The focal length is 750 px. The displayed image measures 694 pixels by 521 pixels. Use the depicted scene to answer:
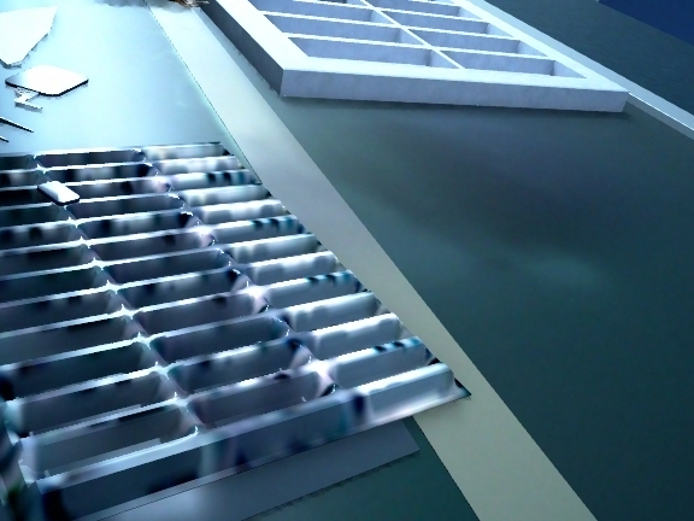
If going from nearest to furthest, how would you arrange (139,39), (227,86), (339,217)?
(339,217) < (227,86) < (139,39)

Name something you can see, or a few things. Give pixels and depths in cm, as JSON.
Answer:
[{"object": "blister tray", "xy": [113, 387], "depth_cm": 24.7}, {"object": "flat white sheet", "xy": [3, 39], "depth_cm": 51.8}]

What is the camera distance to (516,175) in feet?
1.72

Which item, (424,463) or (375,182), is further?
(375,182)

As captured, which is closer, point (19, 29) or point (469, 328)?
point (469, 328)

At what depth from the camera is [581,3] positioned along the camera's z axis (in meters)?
1.21

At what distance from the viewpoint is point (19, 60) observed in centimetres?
48.9

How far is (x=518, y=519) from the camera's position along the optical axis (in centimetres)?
24.2

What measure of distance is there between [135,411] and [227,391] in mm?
30

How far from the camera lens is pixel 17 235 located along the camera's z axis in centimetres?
31.2

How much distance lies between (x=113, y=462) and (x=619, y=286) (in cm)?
29.5

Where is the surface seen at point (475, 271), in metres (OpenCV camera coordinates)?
(0.068, 0.006, 0.394)

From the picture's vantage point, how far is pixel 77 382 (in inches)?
10.06

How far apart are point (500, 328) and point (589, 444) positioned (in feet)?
0.25

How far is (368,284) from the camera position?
13.67 inches

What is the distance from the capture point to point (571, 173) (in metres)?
0.55

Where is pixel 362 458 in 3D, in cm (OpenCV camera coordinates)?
(0.5, 6.6, 25.1)

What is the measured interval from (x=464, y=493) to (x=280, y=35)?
1.539 ft
